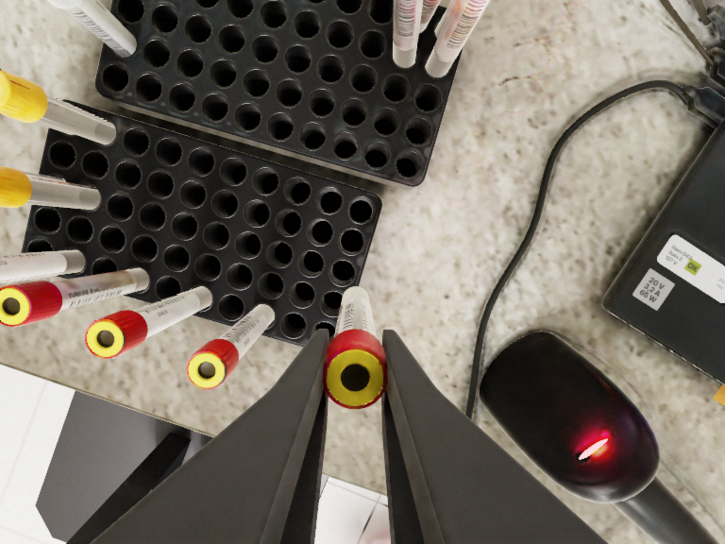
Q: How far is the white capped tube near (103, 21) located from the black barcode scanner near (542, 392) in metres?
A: ~0.281 m
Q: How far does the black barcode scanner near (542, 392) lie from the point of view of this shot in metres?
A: ~0.226 m
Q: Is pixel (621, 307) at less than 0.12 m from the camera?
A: no
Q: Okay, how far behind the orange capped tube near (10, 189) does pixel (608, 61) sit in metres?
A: ~0.078 m
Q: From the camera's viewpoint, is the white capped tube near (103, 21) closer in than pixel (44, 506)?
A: yes
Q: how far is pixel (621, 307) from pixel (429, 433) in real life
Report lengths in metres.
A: ~0.227 m
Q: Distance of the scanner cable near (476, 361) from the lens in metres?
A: ~0.254 m
